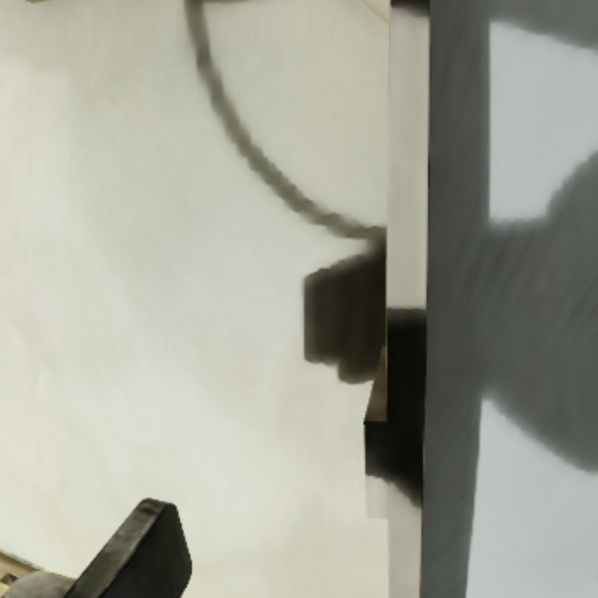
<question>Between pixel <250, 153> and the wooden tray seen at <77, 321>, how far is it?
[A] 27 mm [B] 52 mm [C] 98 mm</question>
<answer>C</answer>
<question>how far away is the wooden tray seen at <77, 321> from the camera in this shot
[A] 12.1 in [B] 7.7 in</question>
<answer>B</answer>
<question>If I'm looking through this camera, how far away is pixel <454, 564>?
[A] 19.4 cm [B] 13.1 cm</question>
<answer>A</answer>
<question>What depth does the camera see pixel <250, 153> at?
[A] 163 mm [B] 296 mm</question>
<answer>A</answer>
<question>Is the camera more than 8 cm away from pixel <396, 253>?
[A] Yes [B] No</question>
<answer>A</answer>
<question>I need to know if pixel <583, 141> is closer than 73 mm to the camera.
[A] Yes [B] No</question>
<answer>B</answer>
